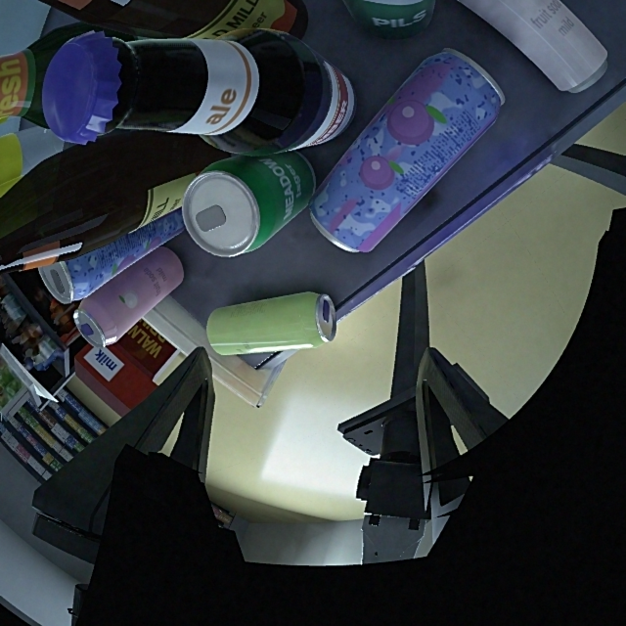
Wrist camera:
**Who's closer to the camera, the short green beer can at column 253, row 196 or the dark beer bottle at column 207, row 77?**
dark beer bottle

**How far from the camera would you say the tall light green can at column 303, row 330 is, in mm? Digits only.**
289

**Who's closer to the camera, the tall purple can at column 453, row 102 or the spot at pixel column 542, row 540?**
spot at pixel column 542, row 540

